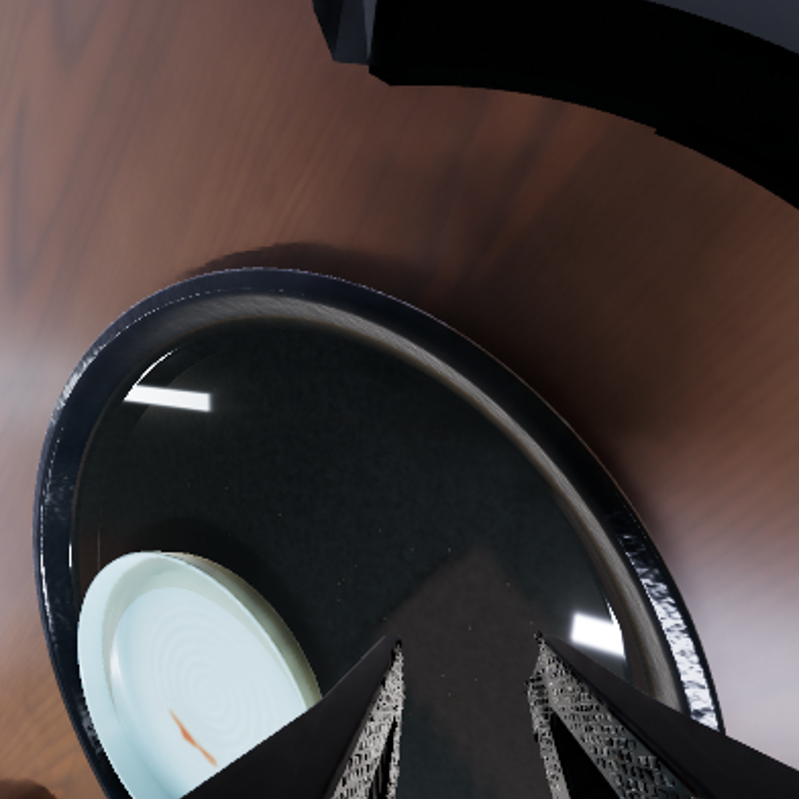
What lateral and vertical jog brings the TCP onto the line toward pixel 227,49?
Left 0.096 m, then up 0.205 m.
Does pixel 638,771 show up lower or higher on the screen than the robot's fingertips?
Lower.
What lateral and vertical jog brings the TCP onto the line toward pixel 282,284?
Left 0.061 m, then up 0.100 m.
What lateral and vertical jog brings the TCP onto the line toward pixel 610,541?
Right 0.041 m, then up 0.022 m.
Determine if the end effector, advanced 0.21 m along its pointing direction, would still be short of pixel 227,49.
Nope.
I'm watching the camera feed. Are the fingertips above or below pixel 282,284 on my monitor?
Below.
